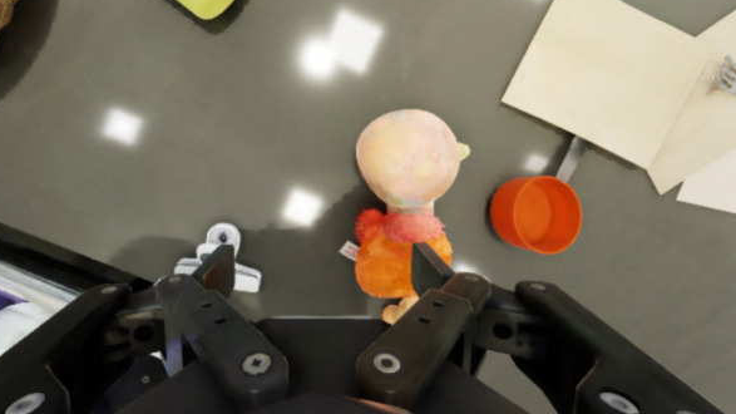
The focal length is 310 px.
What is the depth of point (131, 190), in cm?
31.1
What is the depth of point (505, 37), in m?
0.291
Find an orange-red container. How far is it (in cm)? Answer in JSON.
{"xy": [557, 217], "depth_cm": 30.7}
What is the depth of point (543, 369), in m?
0.091
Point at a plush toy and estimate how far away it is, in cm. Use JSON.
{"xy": [414, 164], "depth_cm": 23.6}
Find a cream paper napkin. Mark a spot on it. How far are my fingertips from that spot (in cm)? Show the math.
Where the fingertips would meet: pixel (323, 254), depth ≈ 16.1 cm
Cream paper napkin: pixel (582, 39), depth ≈ 28.8 cm
Forward = object depth - fingertip depth = 28.8 - 16.1 = 12.7 cm
Right of the fingertips ≈ 24.4 cm
Down from the fingertips ≈ -16.8 cm
Total distance = √(forward² + right² + down²) = √(12.7² + 24.4² + (-16.8)²) = 32.2 cm
